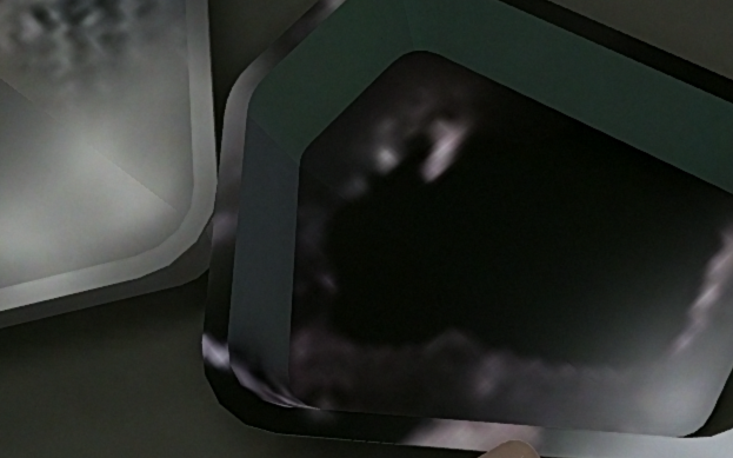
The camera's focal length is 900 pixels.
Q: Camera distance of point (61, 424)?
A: It's about 203 millimeters away.
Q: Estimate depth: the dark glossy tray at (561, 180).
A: 202 millimeters.
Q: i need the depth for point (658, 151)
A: Maybe 198 millimeters.
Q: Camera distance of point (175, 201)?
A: I'd say 220 millimeters.
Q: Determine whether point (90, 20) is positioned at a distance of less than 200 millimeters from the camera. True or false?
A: False
